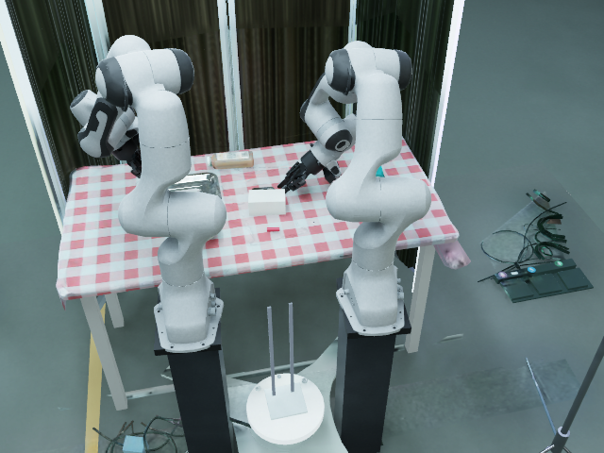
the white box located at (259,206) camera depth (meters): 2.1
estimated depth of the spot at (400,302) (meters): 1.8
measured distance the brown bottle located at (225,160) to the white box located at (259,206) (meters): 0.3
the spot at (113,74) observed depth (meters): 1.4
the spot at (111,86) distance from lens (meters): 1.4
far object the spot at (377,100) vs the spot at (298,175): spot at (298,175)
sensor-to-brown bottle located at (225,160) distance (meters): 2.3
